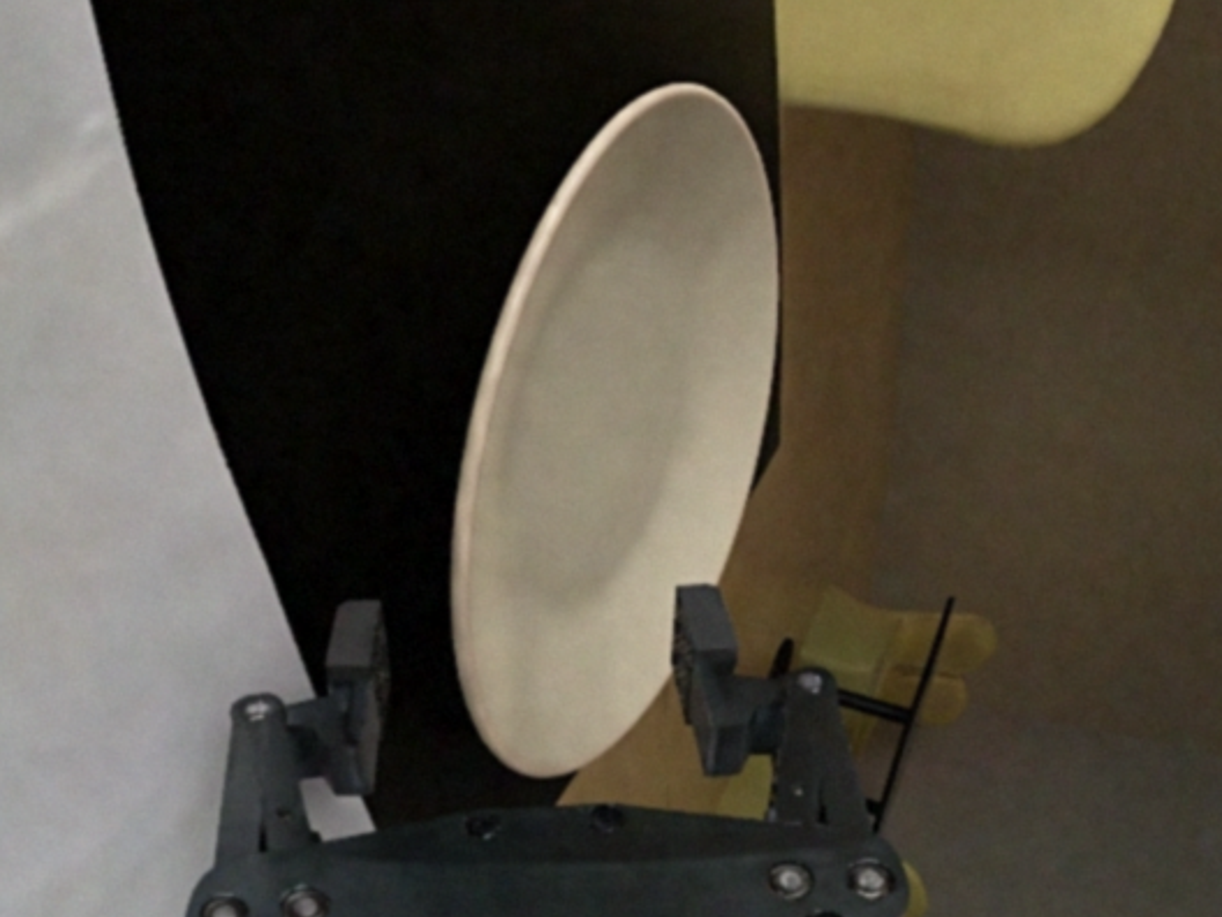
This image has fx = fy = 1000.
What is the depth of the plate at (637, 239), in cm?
23.8
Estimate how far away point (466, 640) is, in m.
0.179
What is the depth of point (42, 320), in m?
0.116
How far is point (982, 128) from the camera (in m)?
0.846
